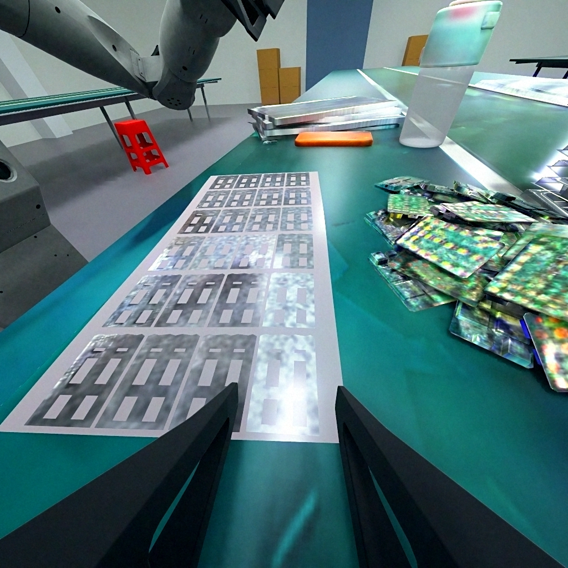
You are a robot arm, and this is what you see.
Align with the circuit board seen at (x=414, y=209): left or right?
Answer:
Right!
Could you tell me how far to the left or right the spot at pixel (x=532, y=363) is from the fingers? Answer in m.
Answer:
Close to 0.142 m right.
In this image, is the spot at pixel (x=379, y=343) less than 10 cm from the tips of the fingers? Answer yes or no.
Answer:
Yes
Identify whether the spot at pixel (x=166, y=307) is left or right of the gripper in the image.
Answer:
My answer: left.
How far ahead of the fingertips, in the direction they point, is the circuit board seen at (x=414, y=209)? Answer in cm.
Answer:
15.4 cm forward.
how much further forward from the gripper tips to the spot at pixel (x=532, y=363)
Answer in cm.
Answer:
2.6 cm more.
